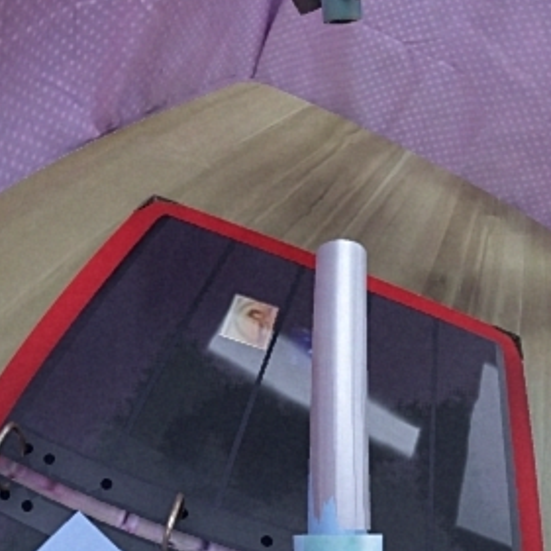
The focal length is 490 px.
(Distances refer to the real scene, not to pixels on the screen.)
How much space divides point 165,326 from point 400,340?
0.507 ft

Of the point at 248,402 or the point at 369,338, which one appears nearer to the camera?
the point at 248,402

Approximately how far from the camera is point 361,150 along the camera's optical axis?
553mm

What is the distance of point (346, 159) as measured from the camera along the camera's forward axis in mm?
521

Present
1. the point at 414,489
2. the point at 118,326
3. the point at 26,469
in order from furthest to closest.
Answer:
the point at 118,326
the point at 414,489
the point at 26,469

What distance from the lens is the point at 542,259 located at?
19.13 inches

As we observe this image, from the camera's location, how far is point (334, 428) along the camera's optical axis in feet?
0.26

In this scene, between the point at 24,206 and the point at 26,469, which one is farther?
the point at 24,206

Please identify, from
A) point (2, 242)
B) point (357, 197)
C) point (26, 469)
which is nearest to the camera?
point (26, 469)

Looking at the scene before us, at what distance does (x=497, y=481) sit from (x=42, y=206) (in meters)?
0.36

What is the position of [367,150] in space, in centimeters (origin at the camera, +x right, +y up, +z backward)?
(10.2, 14.9, -55.8)

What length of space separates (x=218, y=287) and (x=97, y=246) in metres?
0.09

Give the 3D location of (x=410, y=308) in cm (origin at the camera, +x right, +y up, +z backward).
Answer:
(9.9, -2.4, -34.8)

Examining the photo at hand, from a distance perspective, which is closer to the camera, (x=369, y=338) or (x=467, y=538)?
(x=467, y=538)

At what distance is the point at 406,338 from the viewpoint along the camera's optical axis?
32.3 cm

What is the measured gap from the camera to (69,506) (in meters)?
0.19

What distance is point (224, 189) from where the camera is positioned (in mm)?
415

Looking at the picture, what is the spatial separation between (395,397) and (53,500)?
0.20 meters

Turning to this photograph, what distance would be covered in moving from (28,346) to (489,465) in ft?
0.91

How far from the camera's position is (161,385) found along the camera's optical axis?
0.25 meters

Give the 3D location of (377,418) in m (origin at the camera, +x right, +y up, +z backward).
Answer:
(0.057, -0.081, -0.265)

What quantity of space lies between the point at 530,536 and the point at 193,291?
253 millimetres

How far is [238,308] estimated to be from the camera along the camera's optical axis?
306 millimetres
